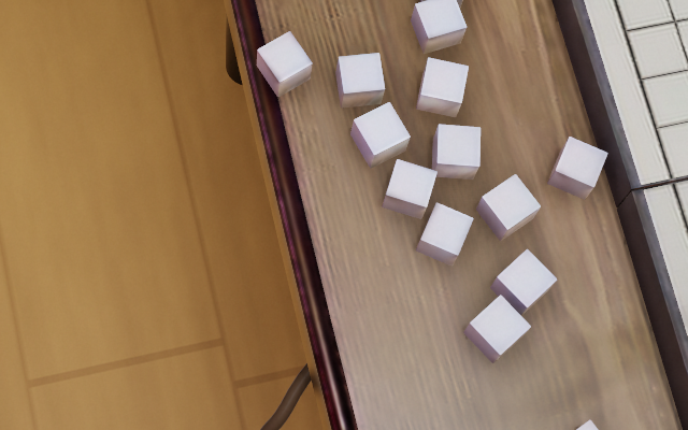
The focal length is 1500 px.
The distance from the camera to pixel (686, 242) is 14.9 in.
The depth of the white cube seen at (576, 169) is 15.3 in.
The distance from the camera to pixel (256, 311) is 45.3 in.
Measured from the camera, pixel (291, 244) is 15.2 in away.
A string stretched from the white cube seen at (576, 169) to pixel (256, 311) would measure 30.6 in.
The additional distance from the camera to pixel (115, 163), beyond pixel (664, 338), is 31.5 in.
